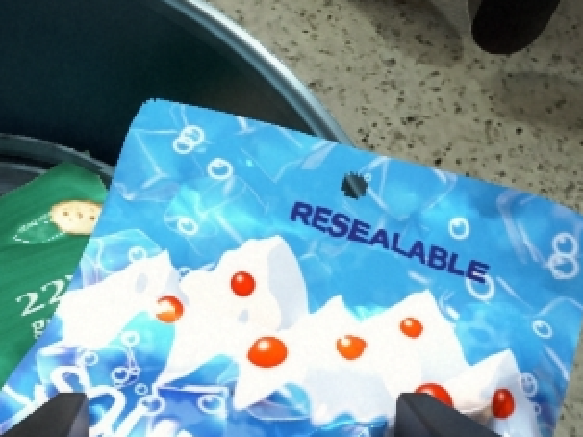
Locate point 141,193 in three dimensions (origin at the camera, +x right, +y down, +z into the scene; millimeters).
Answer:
(-28, -5, 121)

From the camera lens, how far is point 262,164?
4.82 inches

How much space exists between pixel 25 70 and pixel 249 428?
0.171 m

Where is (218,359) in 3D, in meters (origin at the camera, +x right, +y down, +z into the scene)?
(-0.012, 0.023, 0.111)

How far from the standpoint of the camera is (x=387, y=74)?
333 millimetres

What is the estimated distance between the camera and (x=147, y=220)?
0.393 feet

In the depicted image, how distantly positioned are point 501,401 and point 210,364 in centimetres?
4.5

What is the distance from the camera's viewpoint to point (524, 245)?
0.393 feet

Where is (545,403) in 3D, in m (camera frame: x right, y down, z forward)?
(0.038, 0.028, 0.112)

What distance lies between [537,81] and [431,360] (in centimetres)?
26.7

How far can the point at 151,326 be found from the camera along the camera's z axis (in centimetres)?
11.3

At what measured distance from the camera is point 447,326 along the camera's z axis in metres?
0.116

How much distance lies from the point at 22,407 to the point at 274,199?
0.054 metres

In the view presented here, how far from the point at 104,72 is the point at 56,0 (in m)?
0.029

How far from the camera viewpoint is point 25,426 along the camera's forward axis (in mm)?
82

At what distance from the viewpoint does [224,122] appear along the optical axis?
124 mm

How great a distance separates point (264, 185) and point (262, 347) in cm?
2.9

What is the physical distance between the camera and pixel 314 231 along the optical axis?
120 mm
